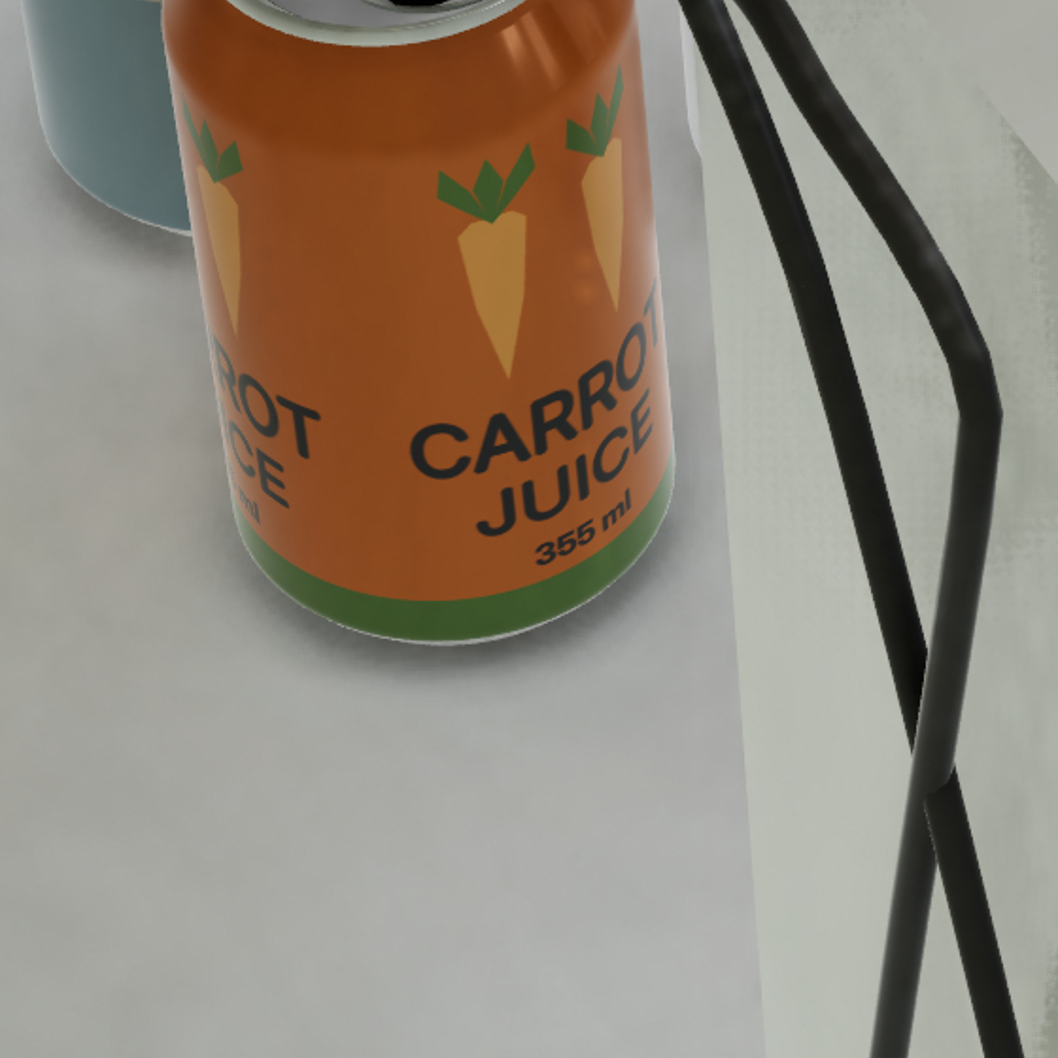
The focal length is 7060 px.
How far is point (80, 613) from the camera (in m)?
1.043
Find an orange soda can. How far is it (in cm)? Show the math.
Pixel: (414, 17)
Endpoints: (191, 230), (651, 191)
Apparent span = sqrt((651 - 191)**2 + (230 - 191)**2) = 462 px
Physical span ~ 6.5 cm
Distance from the camera = focal length * physical span / apparent span = 7060 * 6.5 / 462 = 99.3 cm
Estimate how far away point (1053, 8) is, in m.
0.666
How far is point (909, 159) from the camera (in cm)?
68.4
